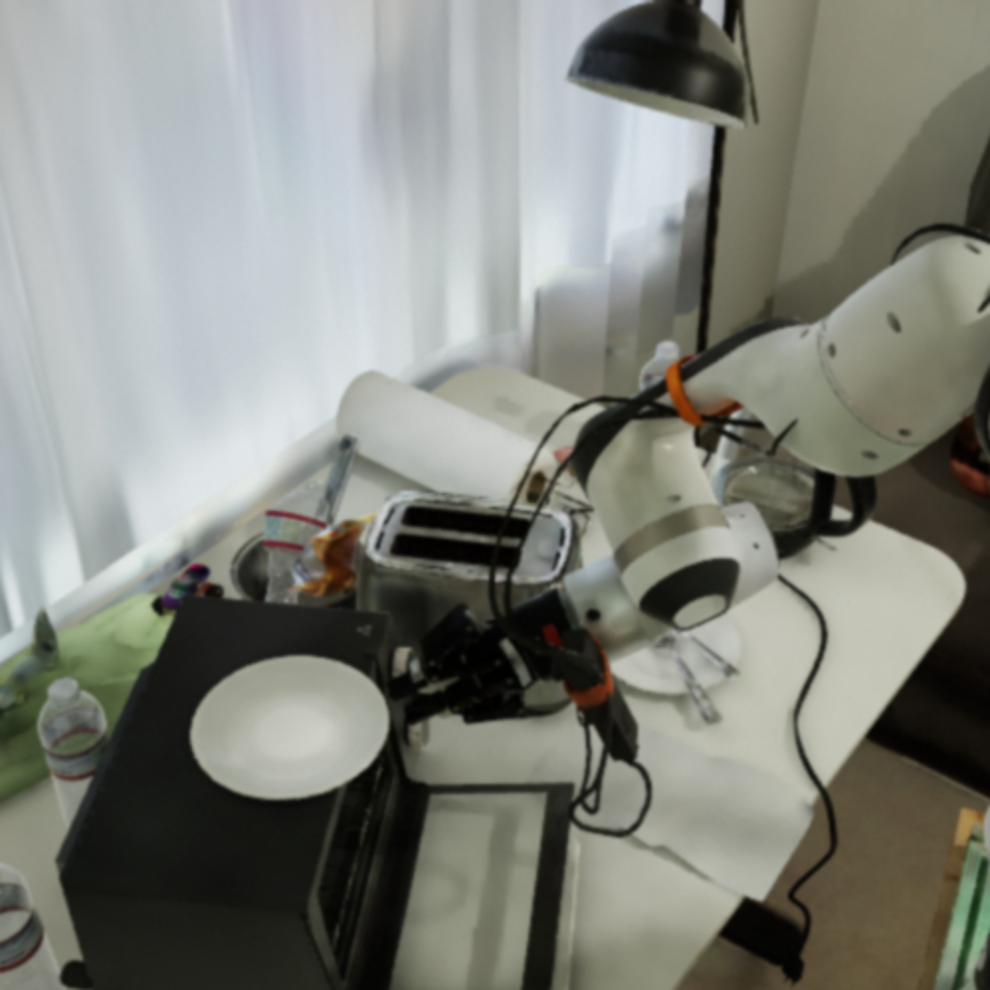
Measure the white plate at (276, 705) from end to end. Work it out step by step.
Actual size ≈ 17.1 cm
Edges: (192, 747), (387, 708)
Apparent size = √((387 − 192)² + (747 − 708)²) = 199 px
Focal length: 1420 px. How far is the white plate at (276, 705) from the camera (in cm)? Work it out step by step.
Distance = focal length × actual size / apparent size = 1420 × 17.1 / 199 = 122.0 cm
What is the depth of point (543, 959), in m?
1.279
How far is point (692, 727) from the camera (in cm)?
156.8
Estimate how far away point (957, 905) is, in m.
1.364
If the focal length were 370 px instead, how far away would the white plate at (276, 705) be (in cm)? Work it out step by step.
Distance = focal length × actual size / apparent size = 370 × 17.1 / 199 = 31.8 cm
